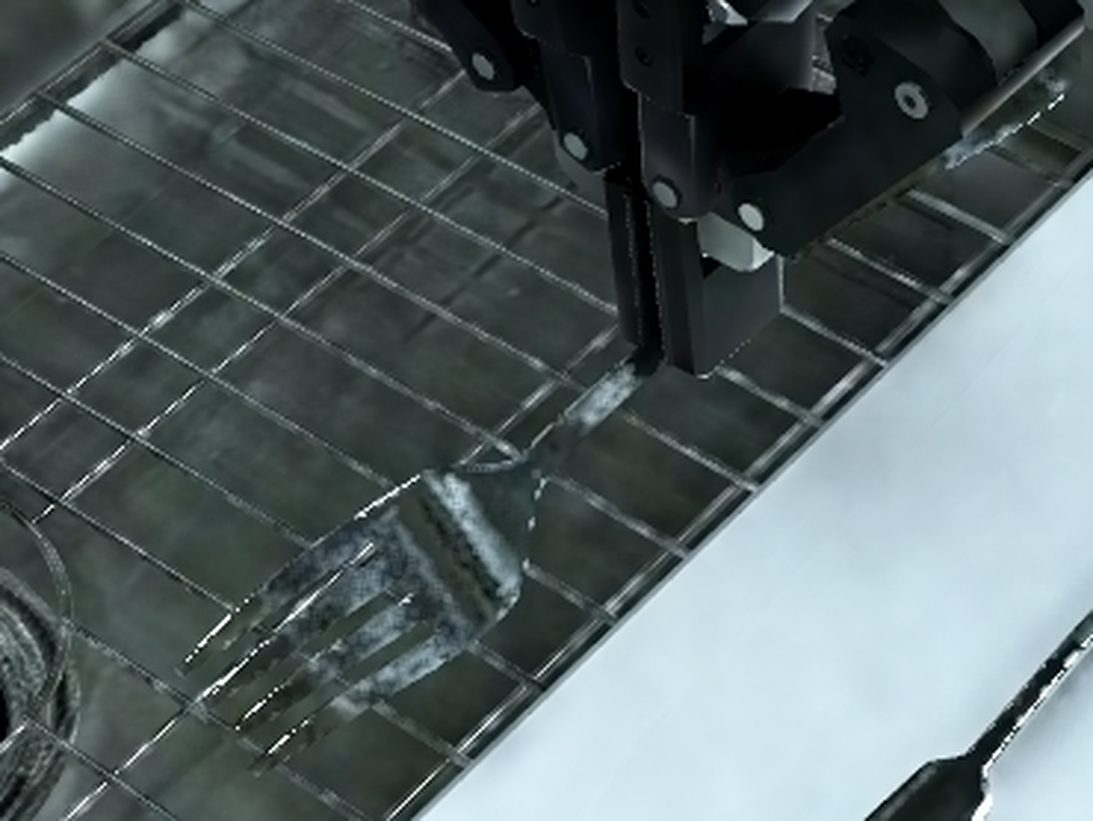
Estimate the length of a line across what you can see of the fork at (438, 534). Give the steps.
True size ≈ 2.5 cm
Opposite edges: (405, 484), (497, 623)
Size in pixels = √((497 − 405)² + (623 − 484)²) = 167 px
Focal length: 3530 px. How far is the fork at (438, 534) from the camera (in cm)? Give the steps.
Distance = focal length × true size / size in pixels = 3530 × 2.5 / 167 = 52.8 cm
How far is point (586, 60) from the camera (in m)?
0.51
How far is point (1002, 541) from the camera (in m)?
0.57
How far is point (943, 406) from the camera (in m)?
0.60
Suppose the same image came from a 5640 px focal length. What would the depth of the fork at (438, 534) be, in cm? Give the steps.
Distance = focal length × true size / size in pixels = 5640 × 2.5 / 167 = 84.4 cm
